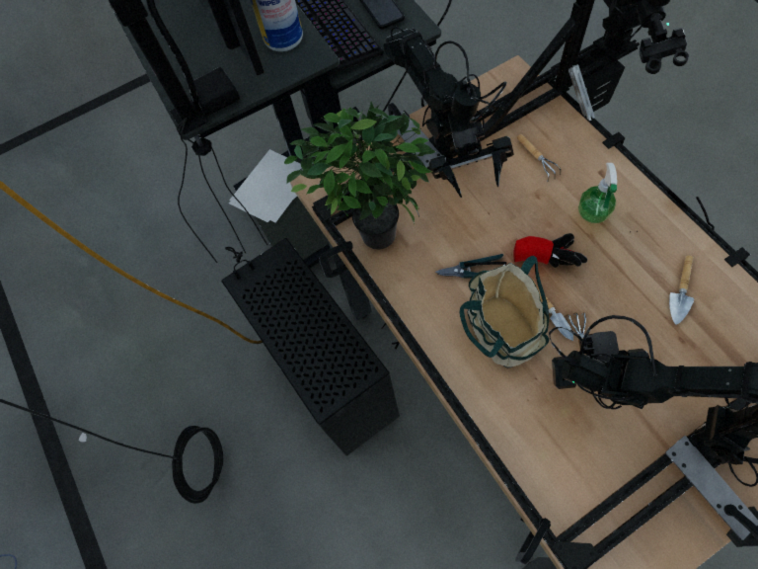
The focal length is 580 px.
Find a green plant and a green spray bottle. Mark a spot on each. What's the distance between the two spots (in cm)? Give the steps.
Green plant: pixel (376, 222), depth ≈ 137.0 cm
Green spray bottle: pixel (601, 202), depth ≈ 136.1 cm
Difference in the image plane ≈ 52.7 cm
Depth difference = 137.0 - 136.1 = 0.9 cm
Distance = √(difference in the image plane² + depth difference²) = √(52.7² + 0.9²) = 52.7 cm
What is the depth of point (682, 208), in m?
1.416
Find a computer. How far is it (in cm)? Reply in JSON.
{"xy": [351, 404], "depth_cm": 161.7}
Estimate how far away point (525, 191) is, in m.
1.473
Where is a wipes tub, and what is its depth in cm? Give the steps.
Position in the image: (287, 24)
Edges: (259, 28), (298, 18)
Span in the image = √((298 - 259)² + (28 - 18)²) = 40 px
Real span ≈ 10.3 cm
Distance from the camera = focal length · real span / span in the image = 580 · 10.3 / 40 = 149.3 cm
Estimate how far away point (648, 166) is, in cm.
250.9
